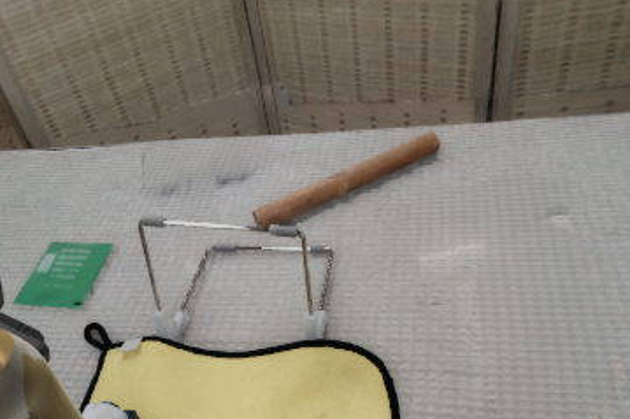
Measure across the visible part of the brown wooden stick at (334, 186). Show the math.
True size ≈ 23.8 cm
Edge pixels: (255, 222), (438, 139)
Apparent size = √((438 − 255)² + (222 − 139)²) = 201 px
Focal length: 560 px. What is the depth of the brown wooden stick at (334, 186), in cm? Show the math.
Distance = focal length × true size / apparent size = 560 × 23.8 / 201 = 66.3 cm
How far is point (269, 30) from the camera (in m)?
1.072
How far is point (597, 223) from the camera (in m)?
0.539
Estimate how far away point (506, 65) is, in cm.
87.2
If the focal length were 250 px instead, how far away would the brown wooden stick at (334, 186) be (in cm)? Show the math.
Distance = focal length × true size / apparent size = 250 × 23.8 / 201 = 29.6 cm
